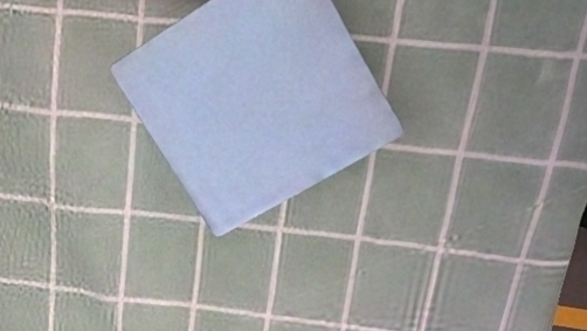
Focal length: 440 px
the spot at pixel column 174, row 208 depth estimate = 216mm
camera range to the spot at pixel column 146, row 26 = 195mm
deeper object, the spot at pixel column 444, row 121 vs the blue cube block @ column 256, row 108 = The spot at pixel column 444, row 121
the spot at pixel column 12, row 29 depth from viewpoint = 182mm
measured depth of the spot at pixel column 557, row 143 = 225mm
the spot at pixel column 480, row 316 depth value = 244mm
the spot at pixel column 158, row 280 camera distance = 221mm
